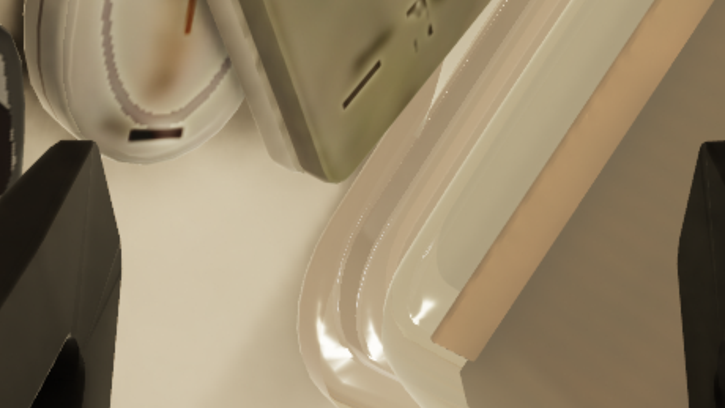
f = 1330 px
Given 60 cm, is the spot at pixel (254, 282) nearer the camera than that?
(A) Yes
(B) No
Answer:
(A)
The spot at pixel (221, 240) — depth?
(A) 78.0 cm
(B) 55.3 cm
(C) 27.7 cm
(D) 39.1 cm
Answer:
(C)
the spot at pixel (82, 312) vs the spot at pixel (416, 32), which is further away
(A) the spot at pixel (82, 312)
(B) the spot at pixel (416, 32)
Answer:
(B)
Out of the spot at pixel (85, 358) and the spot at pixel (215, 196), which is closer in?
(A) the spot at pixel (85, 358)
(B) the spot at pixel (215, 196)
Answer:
(A)
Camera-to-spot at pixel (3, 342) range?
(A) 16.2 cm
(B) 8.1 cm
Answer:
(B)
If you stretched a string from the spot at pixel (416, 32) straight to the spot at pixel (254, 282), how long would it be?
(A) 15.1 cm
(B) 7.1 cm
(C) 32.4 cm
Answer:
(B)
